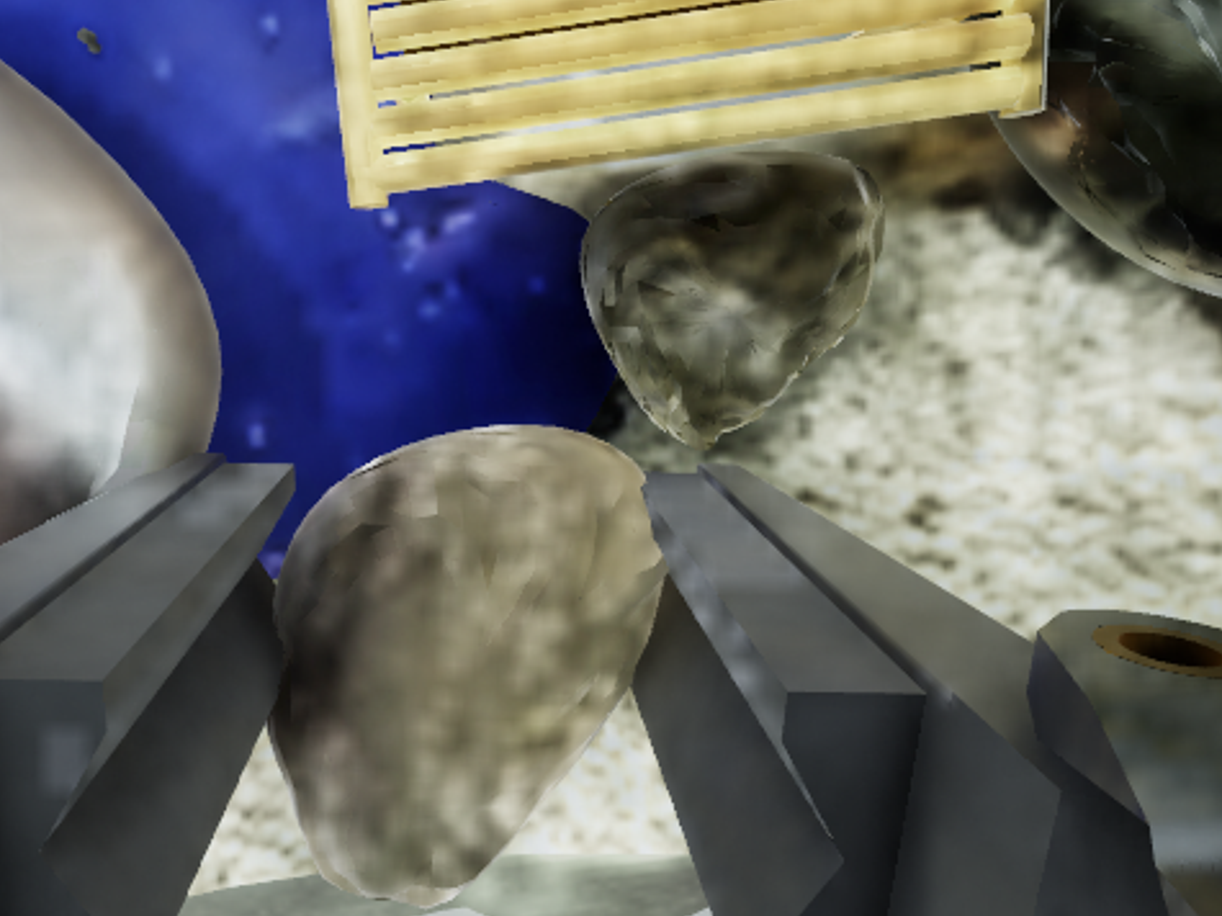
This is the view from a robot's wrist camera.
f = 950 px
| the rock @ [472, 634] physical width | 37 millimetres. |
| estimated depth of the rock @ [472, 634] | 93 millimetres. |
